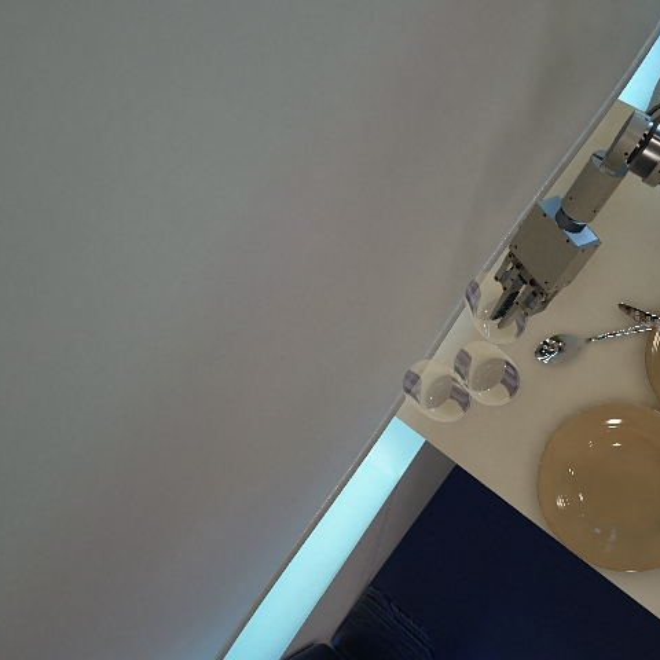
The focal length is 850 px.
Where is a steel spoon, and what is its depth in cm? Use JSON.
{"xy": [567, 345], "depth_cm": 124.4}
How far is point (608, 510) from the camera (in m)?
1.175
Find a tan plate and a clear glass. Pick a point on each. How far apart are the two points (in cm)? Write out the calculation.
Tan plate: pixel (604, 484), depth ≈ 118.4 cm
Clear glass: pixel (488, 385), depth ≈ 126.7 cm
Gap in the image plane ≈ 19.6 cm
Depth gap = 126.7 − 118.4 = 8.3 cm
Distance = √(gap in the image plane² + depth gap²) = √(19.6² + 8.3²) = 21.3 cm
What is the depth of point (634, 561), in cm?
113.5
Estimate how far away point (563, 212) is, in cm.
98.6
